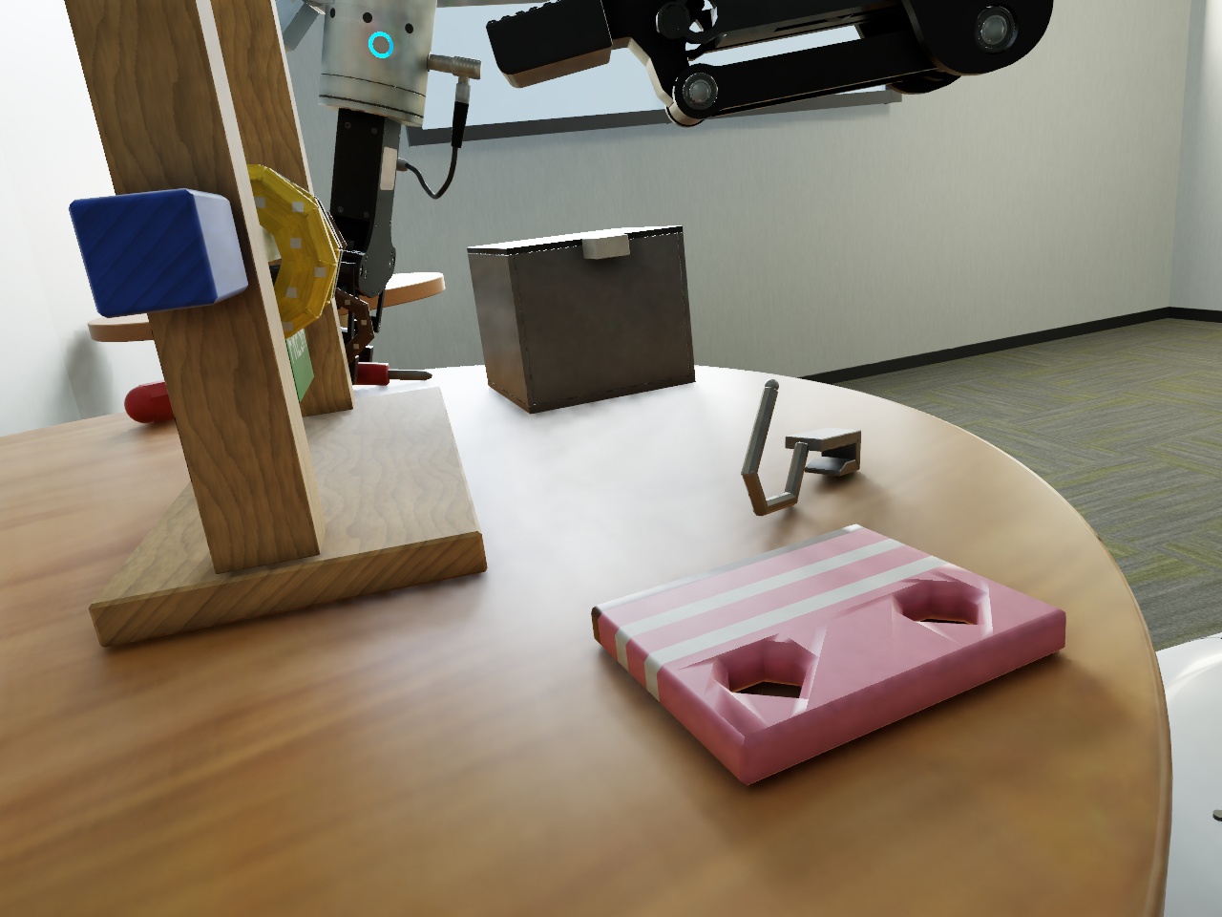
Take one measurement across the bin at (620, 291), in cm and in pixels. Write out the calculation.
True size ≈ 7.9 cm
Edges: (574, 234), (595, 401)
Apparent size = √((595 - 574)² + (401 - 234)²) = 168 px
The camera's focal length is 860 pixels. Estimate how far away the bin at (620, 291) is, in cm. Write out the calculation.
Distance = focal length × true size / apparent size = 860 × 7.9 / 168 = 40.4 cm
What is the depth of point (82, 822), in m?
0.148
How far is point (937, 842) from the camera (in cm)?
12.2
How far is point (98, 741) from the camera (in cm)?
17.3
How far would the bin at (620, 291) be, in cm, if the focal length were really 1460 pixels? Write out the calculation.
Distance = focal length × true size / apparent size = 1460 × 7.9 / 168 = 68.7 cm
